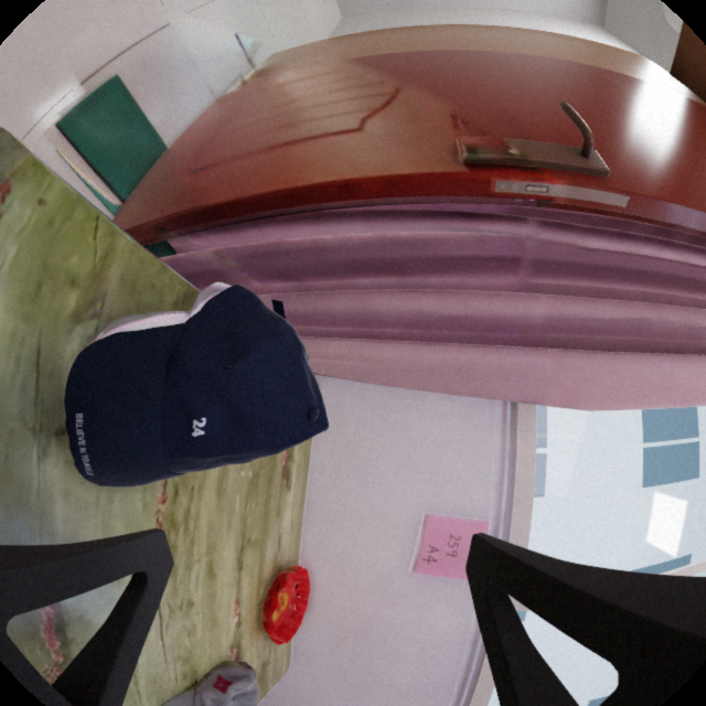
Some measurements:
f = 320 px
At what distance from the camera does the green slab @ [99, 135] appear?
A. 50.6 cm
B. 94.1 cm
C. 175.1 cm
A
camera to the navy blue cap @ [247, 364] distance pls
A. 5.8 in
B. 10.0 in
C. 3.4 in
B
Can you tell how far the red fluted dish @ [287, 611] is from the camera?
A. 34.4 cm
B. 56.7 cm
B
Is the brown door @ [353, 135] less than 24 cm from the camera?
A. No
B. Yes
A
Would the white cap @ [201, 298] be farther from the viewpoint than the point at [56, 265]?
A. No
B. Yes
B
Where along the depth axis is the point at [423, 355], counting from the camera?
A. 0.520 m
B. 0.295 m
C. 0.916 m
A
